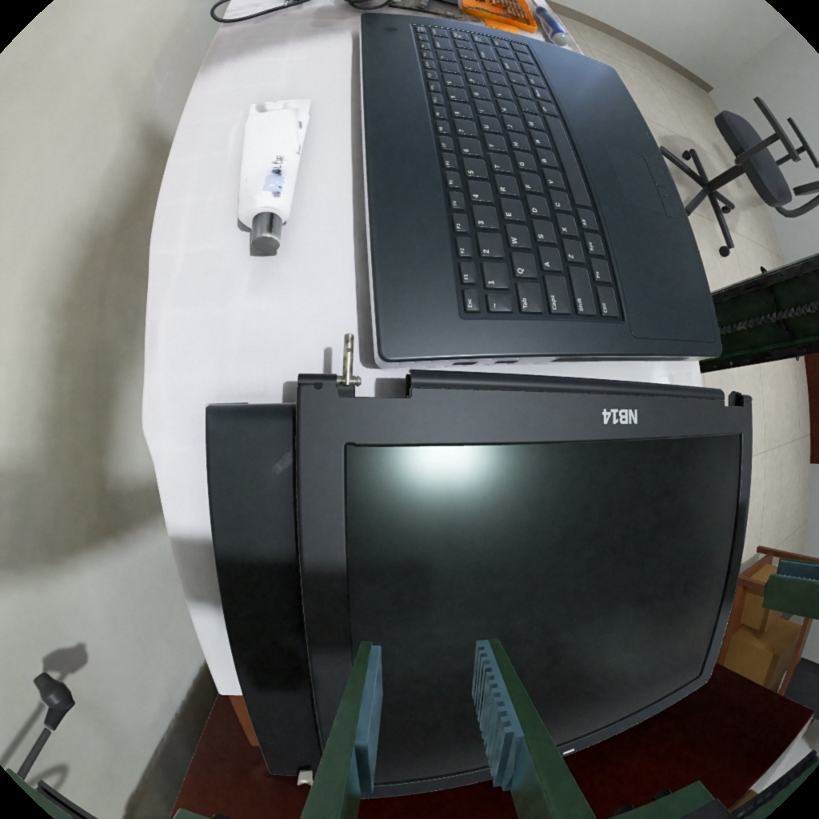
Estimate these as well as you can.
Input: Fingertips: closer than 6 inches to pixel x=261, y=800? Answer in JSON.
Output: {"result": false}
Input: How far does the arm still need to advance before the fingertips are even with the black plastic screen bezel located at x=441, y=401, in inches? Answer in JSON.
Output: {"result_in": 2.2}
Input: sideways and vertical correction to aim the gripper at the black plastic screen bezel, in inches? Answer in JSON. Use signs: + is right and down.
Output: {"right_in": 0.3, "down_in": -3.7}
Input: left or right of the gripper, pixel x=583, y=370? Answer in JSON.
Output: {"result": "right"}
Input: How far must the end effector move forward until its tips are level with pixel x=583, y=370, in inches? Answer in JSON.
Output: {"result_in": 4.7}
